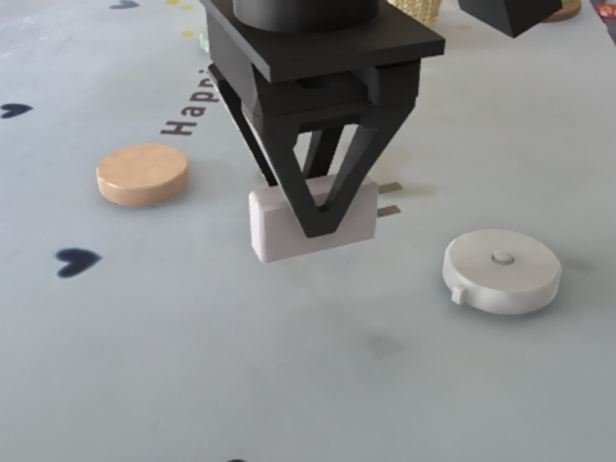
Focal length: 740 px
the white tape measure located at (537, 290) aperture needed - 6 cm
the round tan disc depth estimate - 45 cm
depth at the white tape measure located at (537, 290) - 36 cm
